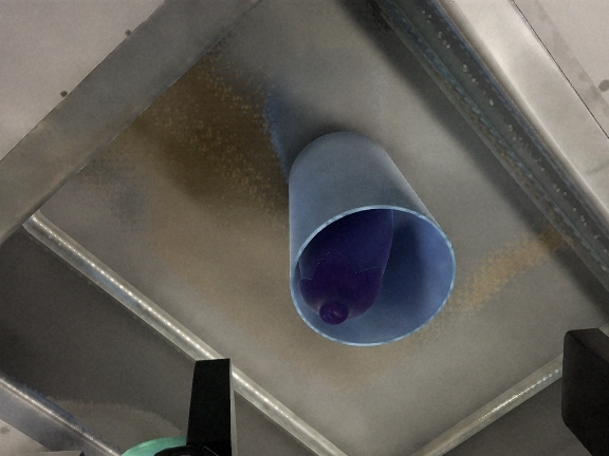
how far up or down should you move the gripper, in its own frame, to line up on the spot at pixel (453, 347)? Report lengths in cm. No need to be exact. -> 6cm down.
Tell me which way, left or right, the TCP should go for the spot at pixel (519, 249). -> Right.
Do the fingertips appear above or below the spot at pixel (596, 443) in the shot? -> Above.
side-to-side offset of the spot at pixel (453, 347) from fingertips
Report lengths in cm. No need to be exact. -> 6cm to the right.
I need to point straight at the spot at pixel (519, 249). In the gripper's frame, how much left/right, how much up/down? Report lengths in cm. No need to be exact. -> 8cm to the right; 2cm down.
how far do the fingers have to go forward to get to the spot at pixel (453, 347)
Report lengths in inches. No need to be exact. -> About 6in.
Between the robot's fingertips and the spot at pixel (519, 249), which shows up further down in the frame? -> The robot's fingertips.
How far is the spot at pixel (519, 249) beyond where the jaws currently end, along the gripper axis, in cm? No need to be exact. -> About 13cm.
